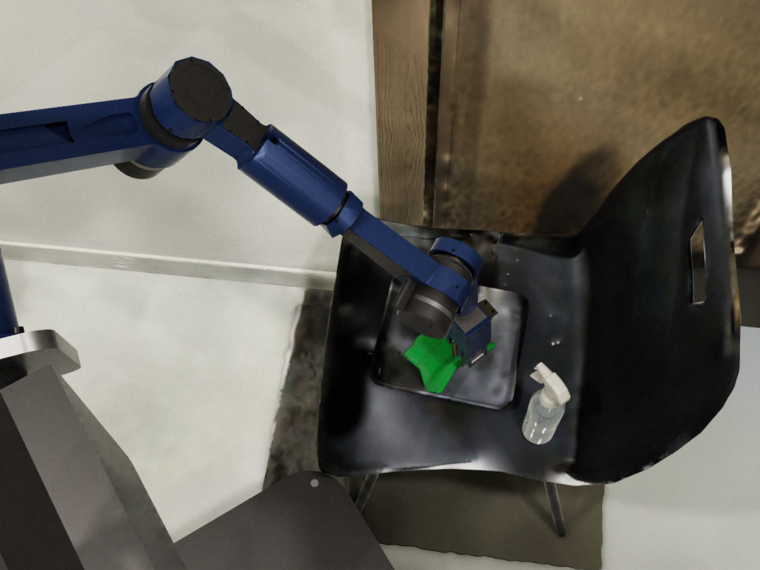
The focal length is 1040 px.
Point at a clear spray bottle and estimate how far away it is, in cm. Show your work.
Location: (542, 424)
Edges: (526, 410), (557, 425)
Size in the image = sqrt((557 - 526)^2 + (425 - 410)^2) = 34 px
Real size: about 4.8 cm
Distance = focal length * real size / size in the image = 1040 * 4.8 / 34 = 146.8 cm
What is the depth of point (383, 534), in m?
1.93
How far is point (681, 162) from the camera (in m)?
1.39
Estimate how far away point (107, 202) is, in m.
1.95
